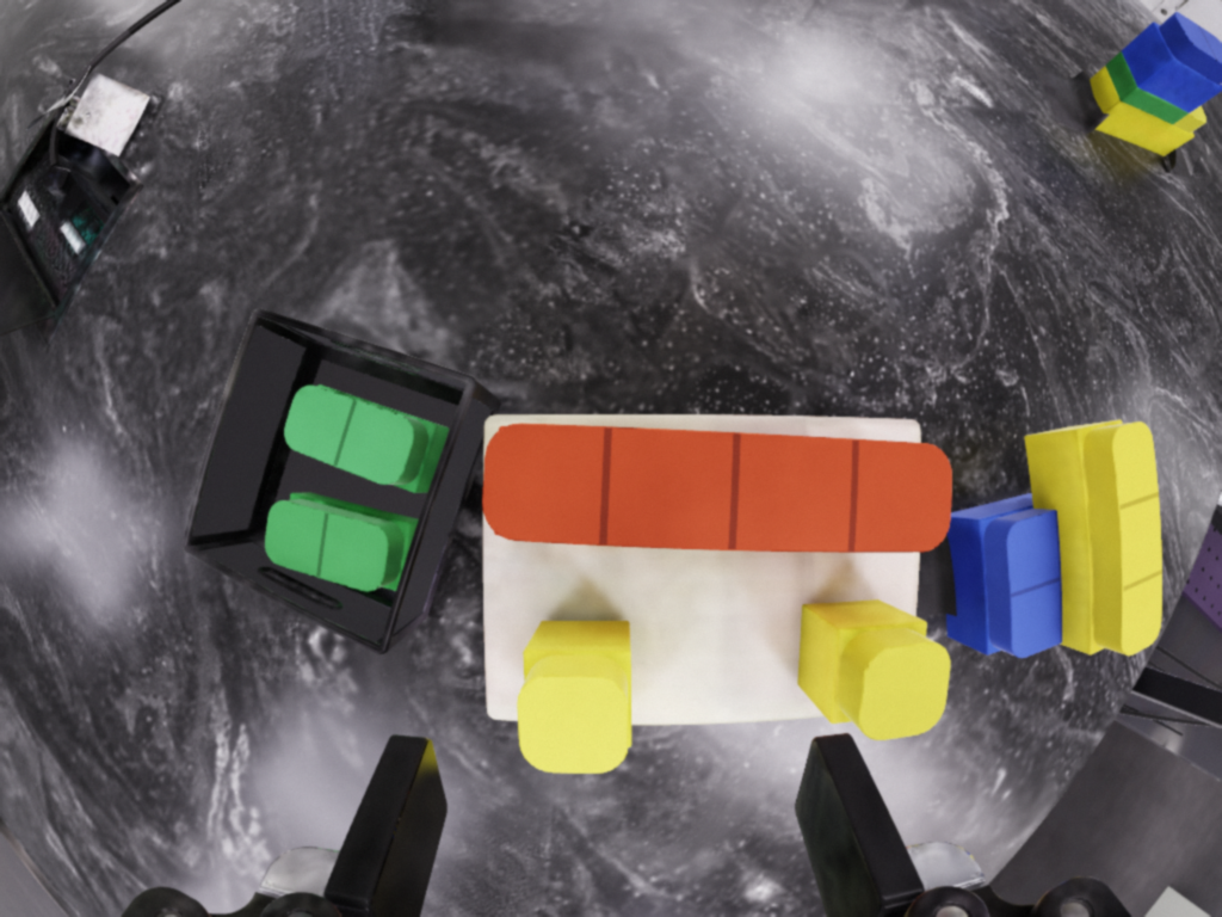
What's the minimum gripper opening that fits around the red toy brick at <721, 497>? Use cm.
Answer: 2.9 cm
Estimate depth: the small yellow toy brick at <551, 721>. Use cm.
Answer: 13.9 cm
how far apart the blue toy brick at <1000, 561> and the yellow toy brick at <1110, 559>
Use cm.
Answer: 4.9 cm
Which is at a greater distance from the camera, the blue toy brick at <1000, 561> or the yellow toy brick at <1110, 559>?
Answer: the blue toy brick
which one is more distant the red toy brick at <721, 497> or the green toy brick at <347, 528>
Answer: the green toy brick
